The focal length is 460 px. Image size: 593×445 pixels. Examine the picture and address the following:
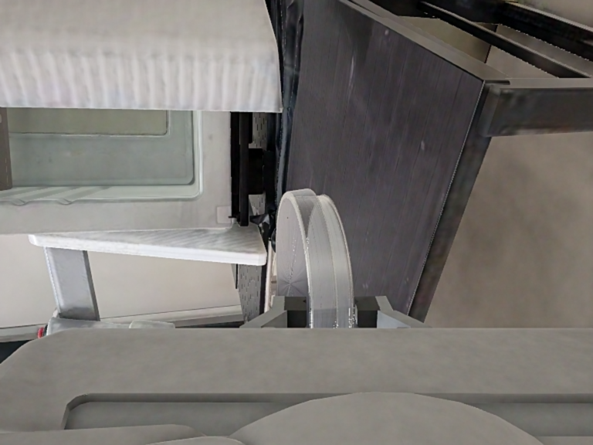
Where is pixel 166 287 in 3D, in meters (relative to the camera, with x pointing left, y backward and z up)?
(0.397, -1.415, -0.199)

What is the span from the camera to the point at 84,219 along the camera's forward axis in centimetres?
48.9

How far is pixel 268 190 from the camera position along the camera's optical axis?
0.530m

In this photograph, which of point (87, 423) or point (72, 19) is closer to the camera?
point (87, 423)

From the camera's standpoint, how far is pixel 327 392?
4.75 inches

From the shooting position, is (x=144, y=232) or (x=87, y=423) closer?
(x=87, y=423)

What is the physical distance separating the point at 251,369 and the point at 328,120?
9.13 inches

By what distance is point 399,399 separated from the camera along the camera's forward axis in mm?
76

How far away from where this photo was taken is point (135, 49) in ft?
0.732

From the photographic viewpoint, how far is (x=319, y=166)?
35.7 centimetres

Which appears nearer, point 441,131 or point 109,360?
point 109,360

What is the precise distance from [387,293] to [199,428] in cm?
15.6

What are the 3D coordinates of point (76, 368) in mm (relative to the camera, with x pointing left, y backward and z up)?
(62, -131, -41)

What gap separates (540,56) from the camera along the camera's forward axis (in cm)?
24.2

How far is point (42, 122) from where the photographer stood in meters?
0.705

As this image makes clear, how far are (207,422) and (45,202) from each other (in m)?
0.442

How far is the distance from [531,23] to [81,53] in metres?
0.303
